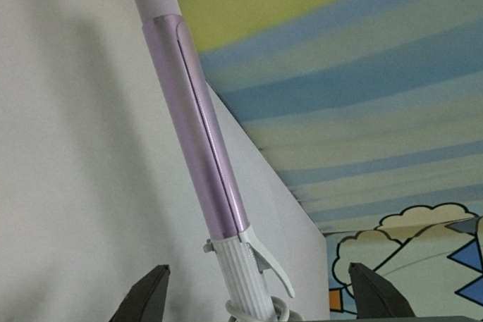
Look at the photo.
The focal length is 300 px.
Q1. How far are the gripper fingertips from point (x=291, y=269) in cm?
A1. 41.2 cm

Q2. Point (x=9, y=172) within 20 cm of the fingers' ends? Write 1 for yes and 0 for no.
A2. 1

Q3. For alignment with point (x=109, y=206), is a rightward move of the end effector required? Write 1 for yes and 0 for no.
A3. 0

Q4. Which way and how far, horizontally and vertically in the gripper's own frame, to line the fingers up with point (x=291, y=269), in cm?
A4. right by 6.6 cm, then down by 30.2 cm

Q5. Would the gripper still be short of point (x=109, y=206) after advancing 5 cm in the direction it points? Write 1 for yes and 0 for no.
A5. 1

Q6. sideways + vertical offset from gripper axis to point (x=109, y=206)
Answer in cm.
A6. left by 10.5 cm, then down by 2.7 cm

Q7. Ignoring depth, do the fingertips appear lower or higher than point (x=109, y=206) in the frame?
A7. lower

